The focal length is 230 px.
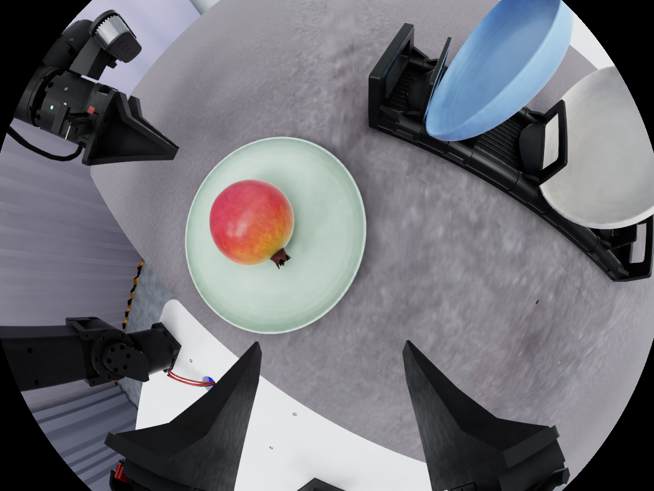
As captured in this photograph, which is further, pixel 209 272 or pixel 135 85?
pixel 135 85

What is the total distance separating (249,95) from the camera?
28.0 cm

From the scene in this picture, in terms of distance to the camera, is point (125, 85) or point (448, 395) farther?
point (125, 85)

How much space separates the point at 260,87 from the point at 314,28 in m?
0.16

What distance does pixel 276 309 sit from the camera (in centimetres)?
23.0

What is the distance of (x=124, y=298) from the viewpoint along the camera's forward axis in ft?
3.77

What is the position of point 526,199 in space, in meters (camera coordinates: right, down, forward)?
(0.212, -0.049, 0.183)

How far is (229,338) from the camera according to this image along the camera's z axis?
24.8cm

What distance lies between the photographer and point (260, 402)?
23.4 centimetres

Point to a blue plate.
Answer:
(495, 56)

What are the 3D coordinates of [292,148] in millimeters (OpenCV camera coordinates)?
(-37, -104, 235)

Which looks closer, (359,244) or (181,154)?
(359,244)

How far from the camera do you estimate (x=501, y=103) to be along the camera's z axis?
0.276 feet

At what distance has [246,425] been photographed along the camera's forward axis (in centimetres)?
8.2

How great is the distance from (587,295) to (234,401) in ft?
1.30

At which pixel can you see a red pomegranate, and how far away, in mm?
(247,219), 168 mm

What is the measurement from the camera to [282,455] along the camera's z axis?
221mm

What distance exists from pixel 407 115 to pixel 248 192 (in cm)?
17.0

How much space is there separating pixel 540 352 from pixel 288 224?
32.5cm
